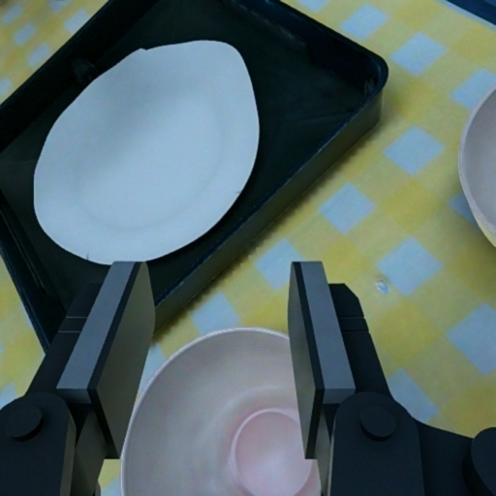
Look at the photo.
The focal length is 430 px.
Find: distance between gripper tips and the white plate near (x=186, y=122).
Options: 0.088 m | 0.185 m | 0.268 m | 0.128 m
0.268 m
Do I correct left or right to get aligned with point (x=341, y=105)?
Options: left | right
right
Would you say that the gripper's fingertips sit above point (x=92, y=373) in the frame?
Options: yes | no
yes
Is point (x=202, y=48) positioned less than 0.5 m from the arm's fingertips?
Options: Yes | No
Yes
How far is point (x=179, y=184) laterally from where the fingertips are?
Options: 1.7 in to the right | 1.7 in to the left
1.7 in to the left
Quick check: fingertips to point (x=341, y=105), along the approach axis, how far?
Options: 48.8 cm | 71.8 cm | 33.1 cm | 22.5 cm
22.5 cm
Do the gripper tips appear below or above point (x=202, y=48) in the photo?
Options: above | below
below
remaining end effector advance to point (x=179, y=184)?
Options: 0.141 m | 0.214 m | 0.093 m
0.214 m
